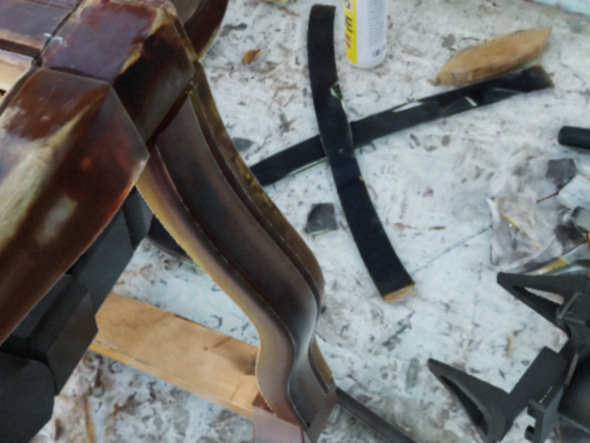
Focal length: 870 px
From the viewpoint of this photo, the tan pointed chunk at (x=508, y=47) is 45.6 inches away.
The direct distance between the tan pointed chunk at (x=508, y=47) and the black strap at (x=459, y=102) works out to 4.2 inches.
Checking the point at (x=380, y=373) against the point at (x=413, y=97), the farther from the camera turns out to be the point at (x=413, y=97).
Measured from the camera, the closer of the point at (x=452, y=311) and the point at (x=332, y=25) is the point at (x=452, y=311).
The camera is separated from the point at (x=9, y=257) by 15.1 inches.
Relative to the camera, the black strap at (x=459, y=102) sits at a depth of 44.4 inches.
